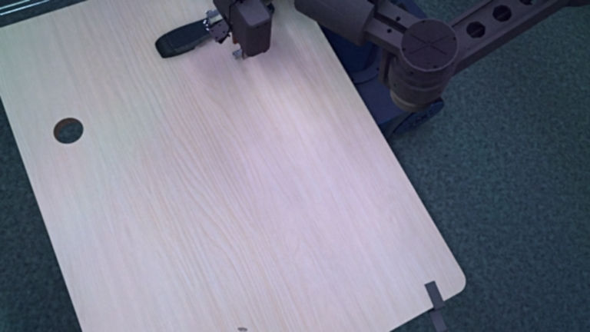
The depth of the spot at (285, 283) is 0.782 meters.
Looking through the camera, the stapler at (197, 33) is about 0.905 meters away.
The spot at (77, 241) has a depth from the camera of 0.773 meters.
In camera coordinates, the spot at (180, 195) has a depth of 0.814 meters.
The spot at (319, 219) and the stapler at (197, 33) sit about 0.424 meters from each other.
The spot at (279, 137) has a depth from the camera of 0.868 meters.
